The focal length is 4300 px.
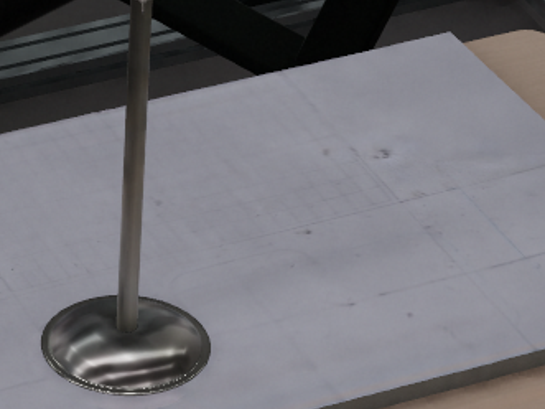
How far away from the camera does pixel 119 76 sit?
5.472 m

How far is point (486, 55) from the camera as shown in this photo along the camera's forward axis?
4.342 metres

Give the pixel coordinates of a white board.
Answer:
(356, 213)

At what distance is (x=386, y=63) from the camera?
4282 millimetres

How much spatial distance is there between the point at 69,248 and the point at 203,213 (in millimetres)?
140

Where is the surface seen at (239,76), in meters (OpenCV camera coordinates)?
(-0.042, -0.163, 5.492)

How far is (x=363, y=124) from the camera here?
418.7cm

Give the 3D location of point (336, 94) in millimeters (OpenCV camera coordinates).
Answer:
(63, -108, 4229)

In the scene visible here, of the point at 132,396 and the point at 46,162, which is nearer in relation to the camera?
the point at 132,396

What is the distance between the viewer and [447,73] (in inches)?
168.22

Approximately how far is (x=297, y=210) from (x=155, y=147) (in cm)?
16.6

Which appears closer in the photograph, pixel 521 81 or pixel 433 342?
pixel 433 342

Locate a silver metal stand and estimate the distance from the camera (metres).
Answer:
(162, 352), 3.832 metres

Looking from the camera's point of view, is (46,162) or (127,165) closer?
(127,165)

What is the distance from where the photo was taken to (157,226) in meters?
4.023

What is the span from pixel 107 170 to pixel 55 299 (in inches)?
8.56

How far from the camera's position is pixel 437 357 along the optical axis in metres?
3.877

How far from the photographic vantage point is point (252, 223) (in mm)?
4037

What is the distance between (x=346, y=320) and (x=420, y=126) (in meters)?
0.338
